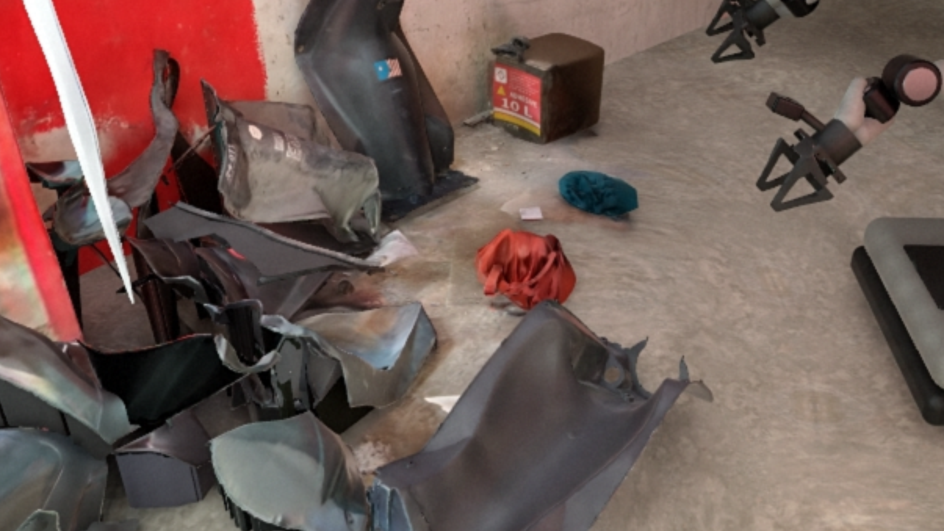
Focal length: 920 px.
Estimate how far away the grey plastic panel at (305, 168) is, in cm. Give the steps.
Physical size ~ 35.9 cm
Opposite edges: (211, 146), (378, 185)
Size in the image = sqrt((378 - 211)**2 + (185 - 146)**2) = 171 px
Distance from the camera = focal length * physical size / size in the image = 920 * 35.9 / 171 = 193.1 cm
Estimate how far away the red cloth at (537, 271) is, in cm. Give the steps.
Physical size ~ 22.4 cm
Opposite edges: (474, 264), (575, 276)
Size in the image = sqrt((575 - 474)**2 + (276 - 264)**2) = 102 px
Distance from the camera = focal length * physical size / size in the image = 920 * 22.4 / 102 = 202.0 cm
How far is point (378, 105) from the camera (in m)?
2.193
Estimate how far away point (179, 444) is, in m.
1.458
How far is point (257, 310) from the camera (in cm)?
147.9
